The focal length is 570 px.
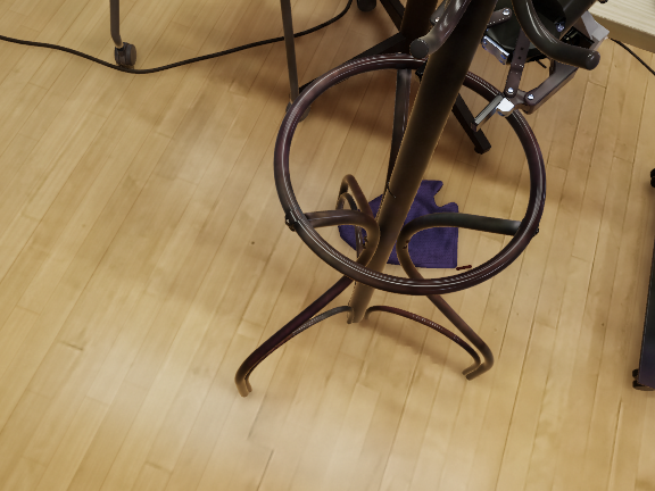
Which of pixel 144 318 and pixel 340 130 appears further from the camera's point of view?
pixel 340 130

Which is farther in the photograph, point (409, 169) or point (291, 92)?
point (291, 92)

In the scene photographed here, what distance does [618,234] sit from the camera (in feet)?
4.689

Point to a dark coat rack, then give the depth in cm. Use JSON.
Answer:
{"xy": [407, 161], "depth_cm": 63.7}

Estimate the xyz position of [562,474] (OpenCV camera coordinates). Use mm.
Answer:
(502, 490, 1195)

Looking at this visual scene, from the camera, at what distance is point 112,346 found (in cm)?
123.4

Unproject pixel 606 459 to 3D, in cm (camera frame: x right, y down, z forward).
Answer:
(60.7, 46.6, 121.3)

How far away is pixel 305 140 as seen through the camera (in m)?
1.470

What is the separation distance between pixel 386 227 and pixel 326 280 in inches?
21.54

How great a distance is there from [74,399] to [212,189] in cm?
55.8

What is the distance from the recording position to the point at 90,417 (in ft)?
3.856

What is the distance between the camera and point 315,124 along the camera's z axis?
1491 mm

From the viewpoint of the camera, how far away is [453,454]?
3.923 ft

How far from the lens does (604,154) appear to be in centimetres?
152.3

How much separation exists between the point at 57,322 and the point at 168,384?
0.930ft

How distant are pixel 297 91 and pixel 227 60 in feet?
0.957

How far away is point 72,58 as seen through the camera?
4.969 feet

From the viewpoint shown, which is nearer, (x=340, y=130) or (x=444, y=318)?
(x=444, y=318)
